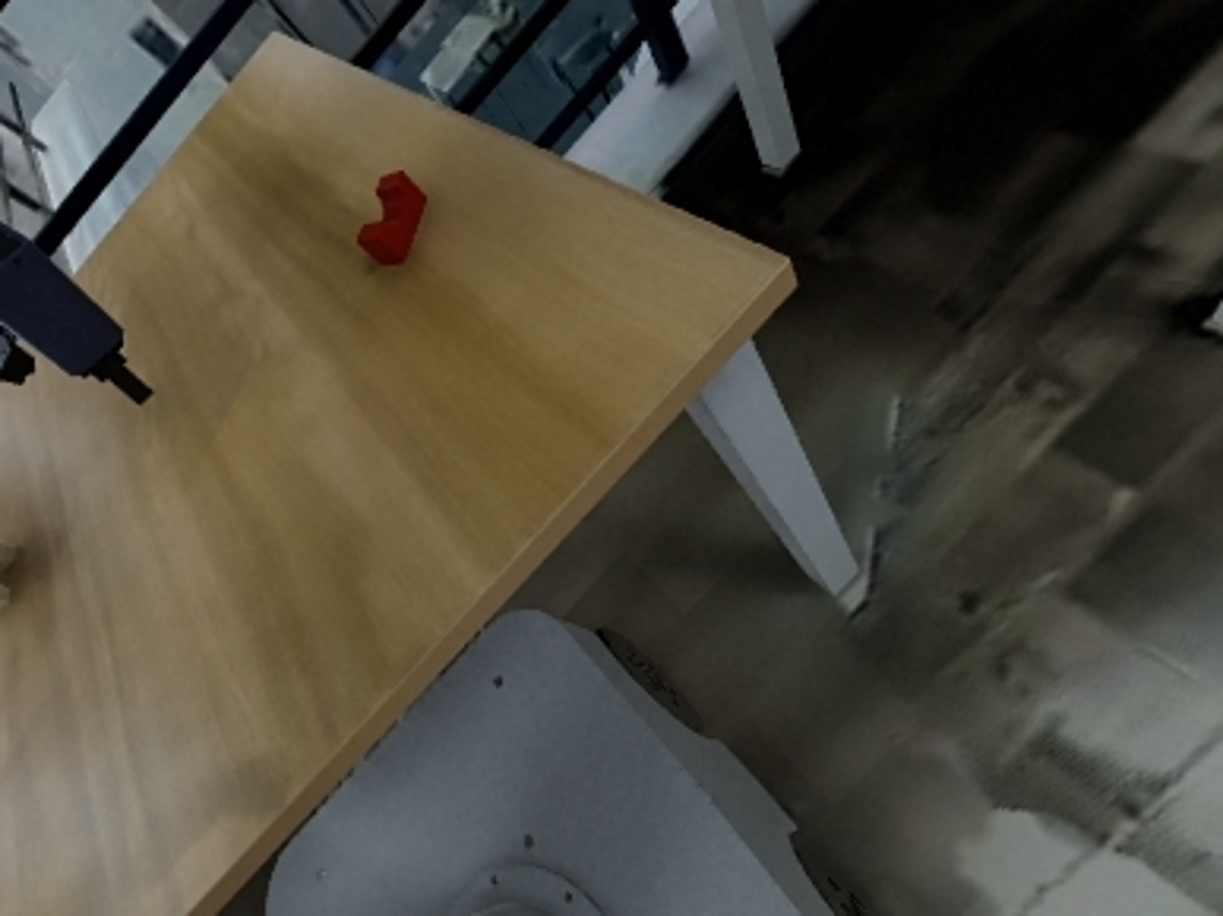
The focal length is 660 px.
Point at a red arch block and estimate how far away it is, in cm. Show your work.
Position in the image: (383, 232)
Edges: (376, 262), (409, 177)
Size in the image = sqrt((409 - 376)^2 + (262 - 177)^2) = 91 px
True size ≈ 6.6 cm
Depth = focal length * true size / size in the image = 660 * 6.6 / 91 = 47.9 cm
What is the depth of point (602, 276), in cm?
37.9
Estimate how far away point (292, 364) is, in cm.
51.0
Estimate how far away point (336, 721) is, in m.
0.35
